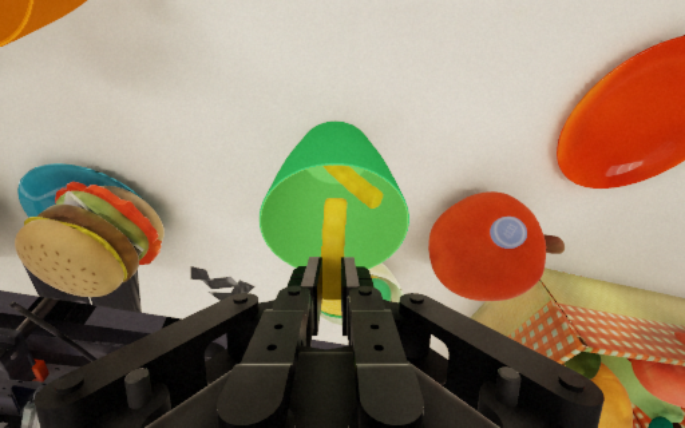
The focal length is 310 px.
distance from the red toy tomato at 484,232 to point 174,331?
about 182 mm
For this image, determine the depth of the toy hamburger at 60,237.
about 188 mm
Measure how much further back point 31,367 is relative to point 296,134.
about 132 mm
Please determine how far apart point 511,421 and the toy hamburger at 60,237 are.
about 243 mm
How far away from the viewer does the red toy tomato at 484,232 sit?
about 202 mm
